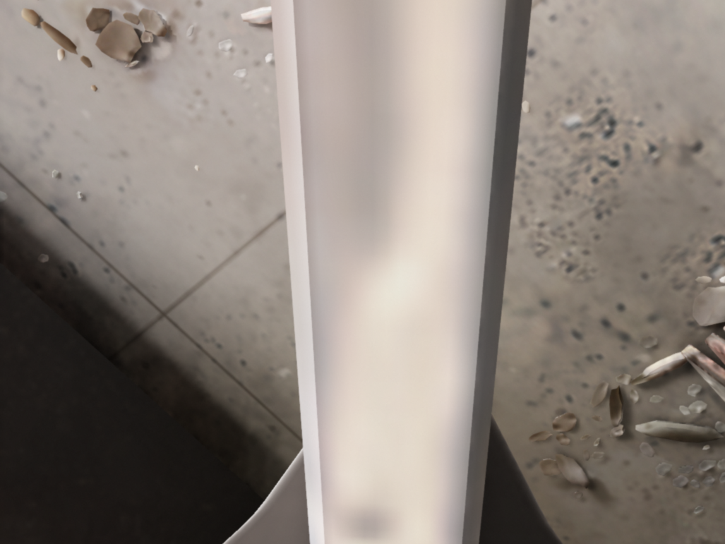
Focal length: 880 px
1. Give your best guess for how wide the flat fragment at pixel column 121, row 48 is. Measure in centimetres.
1.8 centimeters.
2. I want to know how far the flat fragment at pixel column 121, row 48 is from the camera. Measure in centimetres.
41.9 centimeters.
